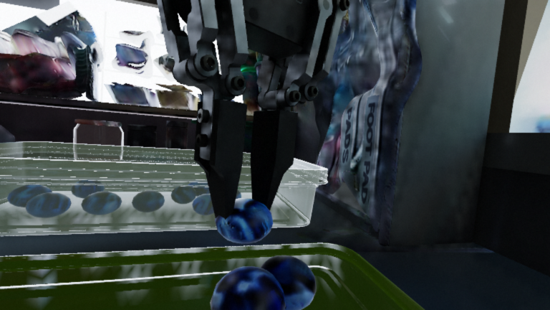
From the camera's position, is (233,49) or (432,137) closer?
(233,49)

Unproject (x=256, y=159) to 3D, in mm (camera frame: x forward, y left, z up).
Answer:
(124, 9, -2)

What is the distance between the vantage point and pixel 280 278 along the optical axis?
3.67 inches

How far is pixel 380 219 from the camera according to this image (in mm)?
198

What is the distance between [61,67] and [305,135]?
30.80 inches

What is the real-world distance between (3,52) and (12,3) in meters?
0.37

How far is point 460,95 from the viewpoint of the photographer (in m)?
0.20

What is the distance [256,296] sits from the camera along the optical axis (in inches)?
3.16

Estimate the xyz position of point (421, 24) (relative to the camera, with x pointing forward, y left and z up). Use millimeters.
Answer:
(185, -113, 101)

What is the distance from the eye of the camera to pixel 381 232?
0.20m

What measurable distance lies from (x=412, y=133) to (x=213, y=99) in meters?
0.17

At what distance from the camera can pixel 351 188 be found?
244 millimetres

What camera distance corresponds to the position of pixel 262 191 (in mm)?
121

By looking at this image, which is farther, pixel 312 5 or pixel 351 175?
pixel 351 175

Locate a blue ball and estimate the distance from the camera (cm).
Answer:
[239, 224], 10.3 cm

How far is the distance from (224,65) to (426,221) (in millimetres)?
206

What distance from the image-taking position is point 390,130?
18.9 centimetres

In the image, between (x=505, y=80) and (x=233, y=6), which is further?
(x=505, y=80)
